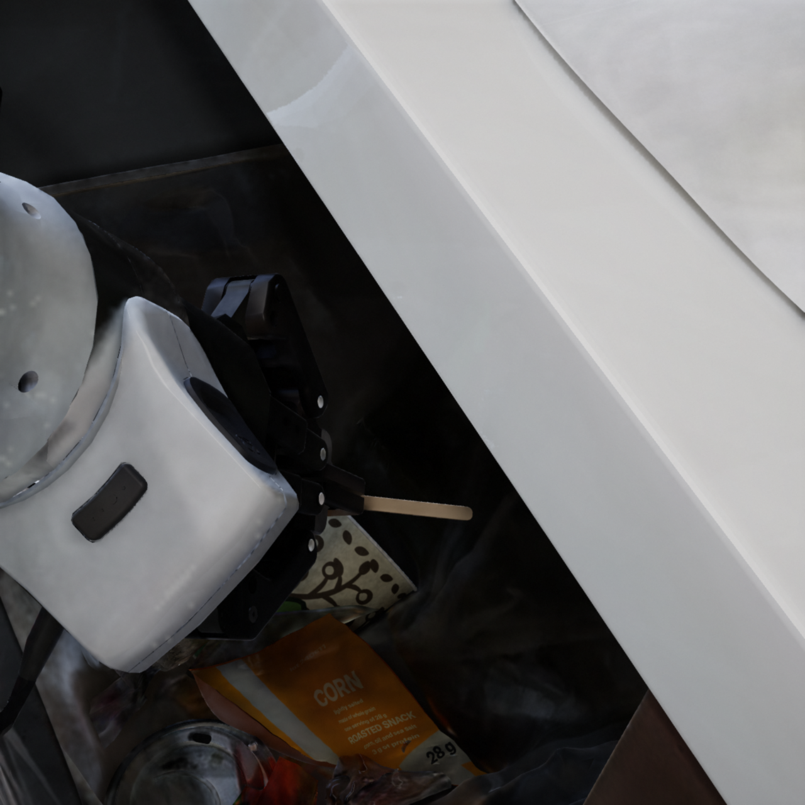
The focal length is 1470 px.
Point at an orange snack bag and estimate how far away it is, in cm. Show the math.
Location: (308, 714)
Edge pixels: (296, 759), (393, 671)
Apparent size = sqrt((393 - 296)**2 + (759 - 671)**2) = 131 px
Actual size ~ 7.0 cm
Distance = focal length * actual size / apparent size = 1470 * 7.0 / 131 = 78.5 cm
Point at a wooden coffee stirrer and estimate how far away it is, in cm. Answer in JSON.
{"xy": [436, 509], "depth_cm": 59.3}
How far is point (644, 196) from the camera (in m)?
0.245
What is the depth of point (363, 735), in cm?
73.6
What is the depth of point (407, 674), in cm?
75.9
